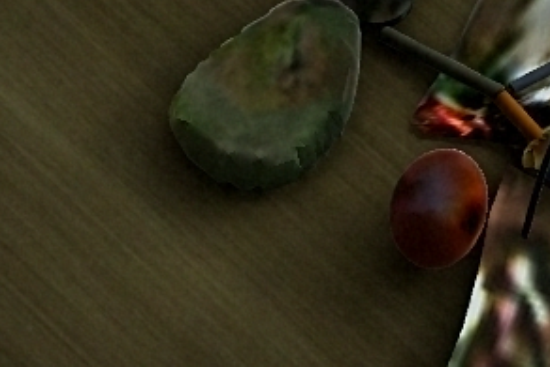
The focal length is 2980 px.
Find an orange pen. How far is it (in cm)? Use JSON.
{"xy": [526, 123], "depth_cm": 151.8}
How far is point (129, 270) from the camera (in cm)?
150.7
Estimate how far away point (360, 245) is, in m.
1.508
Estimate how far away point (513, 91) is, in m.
1.533
